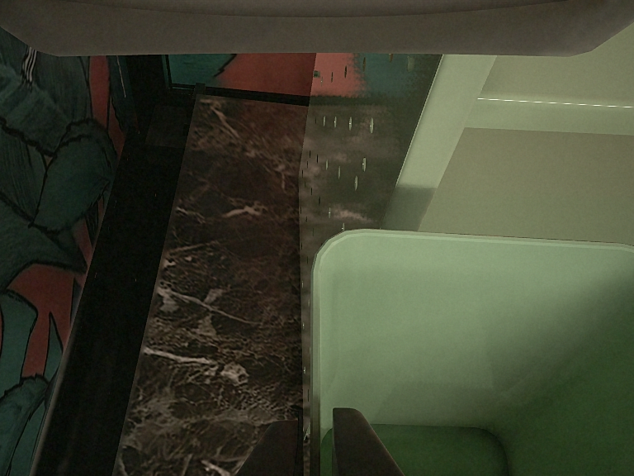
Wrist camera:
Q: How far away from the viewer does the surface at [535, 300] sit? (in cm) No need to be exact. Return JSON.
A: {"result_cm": 14}
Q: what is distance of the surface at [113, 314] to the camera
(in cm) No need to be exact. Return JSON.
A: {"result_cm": 46}
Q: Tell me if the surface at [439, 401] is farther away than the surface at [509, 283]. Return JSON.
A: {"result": true}
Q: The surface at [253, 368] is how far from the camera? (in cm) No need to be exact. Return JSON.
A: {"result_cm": 40}
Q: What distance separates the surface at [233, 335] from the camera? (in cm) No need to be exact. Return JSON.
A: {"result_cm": 41}
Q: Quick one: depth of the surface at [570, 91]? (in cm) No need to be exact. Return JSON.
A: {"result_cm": 15}
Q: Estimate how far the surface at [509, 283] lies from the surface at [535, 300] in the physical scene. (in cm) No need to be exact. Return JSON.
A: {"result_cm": 1}
